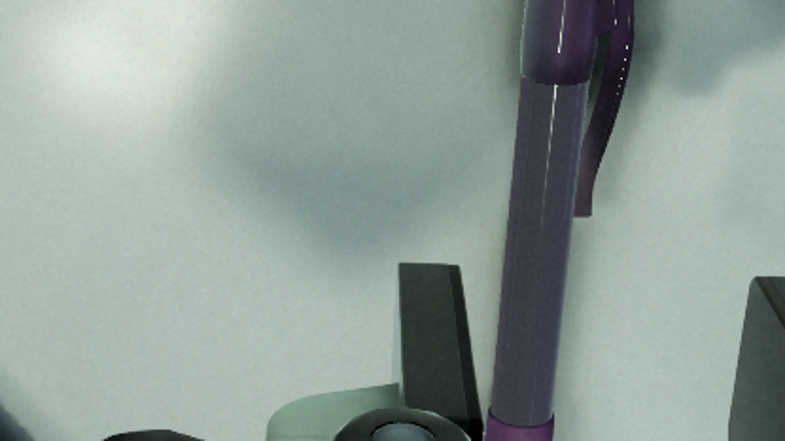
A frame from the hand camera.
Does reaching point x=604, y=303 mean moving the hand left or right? right
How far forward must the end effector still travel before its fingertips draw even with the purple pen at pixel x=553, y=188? 6.4 cm
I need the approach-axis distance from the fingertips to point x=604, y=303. 7.6 cm
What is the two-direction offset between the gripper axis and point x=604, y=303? right: 1.4 cm / down: 2.7 cm
